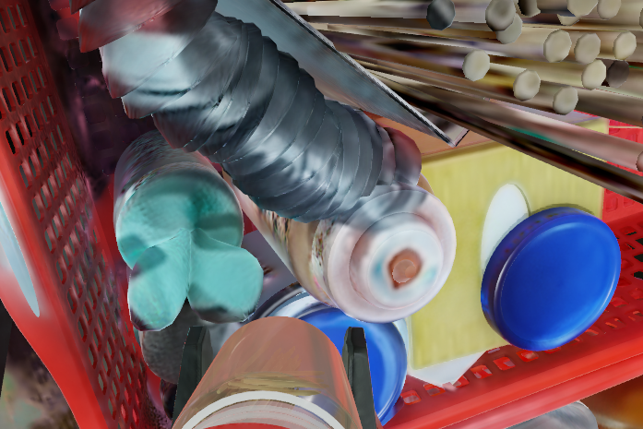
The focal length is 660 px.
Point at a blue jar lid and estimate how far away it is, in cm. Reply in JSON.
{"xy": [564, 279], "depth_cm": 35.5}
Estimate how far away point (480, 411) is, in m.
0.37
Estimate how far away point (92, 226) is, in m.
0.36
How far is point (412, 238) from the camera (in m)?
0.24
